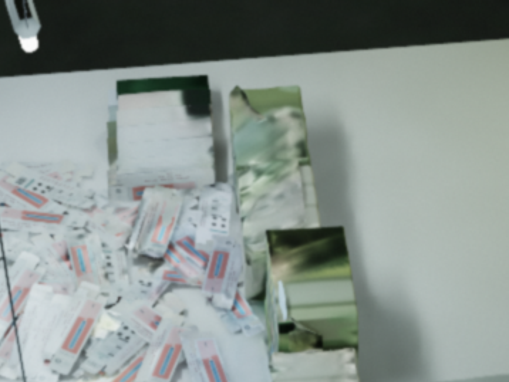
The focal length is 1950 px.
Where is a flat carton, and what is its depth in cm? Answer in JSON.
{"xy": [56, 168], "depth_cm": 465.0}
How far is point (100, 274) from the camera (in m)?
4.312
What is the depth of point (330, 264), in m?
4.045
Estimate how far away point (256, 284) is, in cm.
424.3
